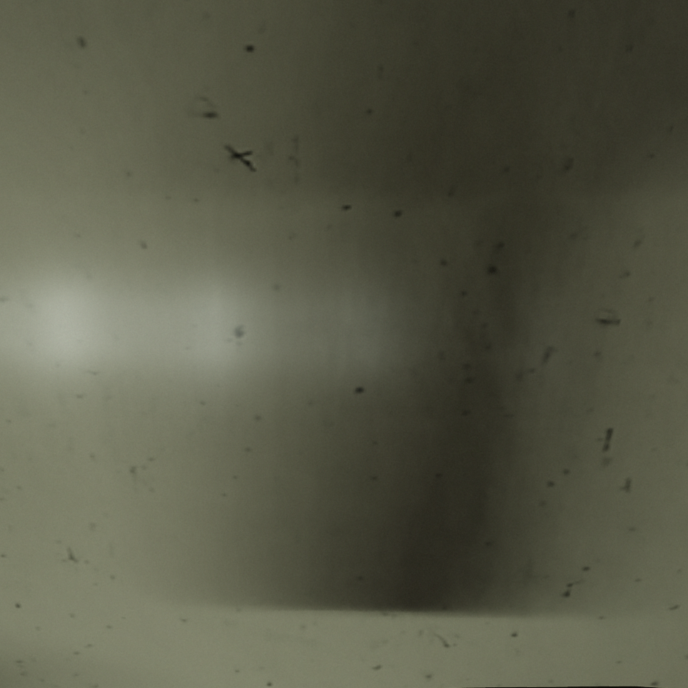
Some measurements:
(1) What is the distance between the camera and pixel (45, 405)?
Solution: About 16.3 cm
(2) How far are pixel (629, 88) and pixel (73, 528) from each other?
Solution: About 15.6 cm
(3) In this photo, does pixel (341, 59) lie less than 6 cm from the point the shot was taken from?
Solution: No
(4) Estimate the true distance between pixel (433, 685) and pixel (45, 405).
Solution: About 13.4 cm
